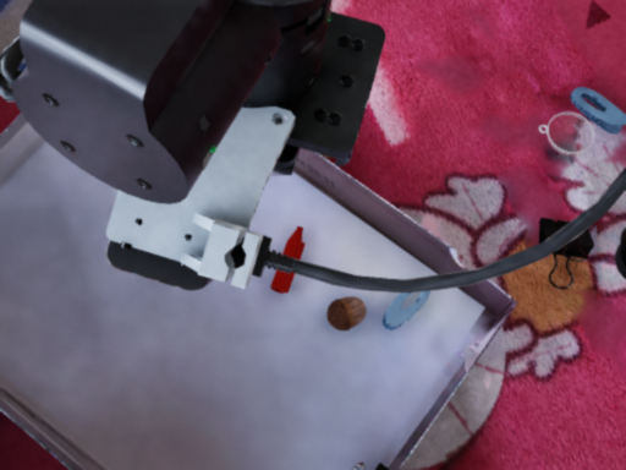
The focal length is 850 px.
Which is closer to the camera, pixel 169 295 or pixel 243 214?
pixel 243 214

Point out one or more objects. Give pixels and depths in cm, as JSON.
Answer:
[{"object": "blue hair clip", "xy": [393, 315], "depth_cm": 47.5}, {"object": "black binder clip", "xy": [571, 251], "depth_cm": 50.0}, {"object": "brown acorn", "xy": [349, 315], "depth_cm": 46.8}, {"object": "red pointed cylinder", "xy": [296, 238], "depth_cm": 48.9}]

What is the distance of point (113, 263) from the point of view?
333 mm

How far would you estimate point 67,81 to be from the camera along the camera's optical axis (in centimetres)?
21.6

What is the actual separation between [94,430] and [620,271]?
12.37 inches

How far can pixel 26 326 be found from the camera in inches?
18.68

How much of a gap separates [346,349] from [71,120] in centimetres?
27.5

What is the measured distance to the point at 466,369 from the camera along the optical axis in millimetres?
449

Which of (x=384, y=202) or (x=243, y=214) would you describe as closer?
(x=243, y=214)

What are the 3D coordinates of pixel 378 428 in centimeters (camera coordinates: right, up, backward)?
(3.6, -10.7, -46.6)

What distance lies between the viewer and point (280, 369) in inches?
18.66

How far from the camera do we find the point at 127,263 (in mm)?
332

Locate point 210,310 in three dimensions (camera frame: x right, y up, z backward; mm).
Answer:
(-58, -43, -483)

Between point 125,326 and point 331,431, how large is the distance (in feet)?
0.425

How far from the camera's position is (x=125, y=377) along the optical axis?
46.8cm

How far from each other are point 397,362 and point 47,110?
290 mm

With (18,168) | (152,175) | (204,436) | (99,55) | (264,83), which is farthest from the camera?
(18,168)

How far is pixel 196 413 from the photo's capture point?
1.523 ft
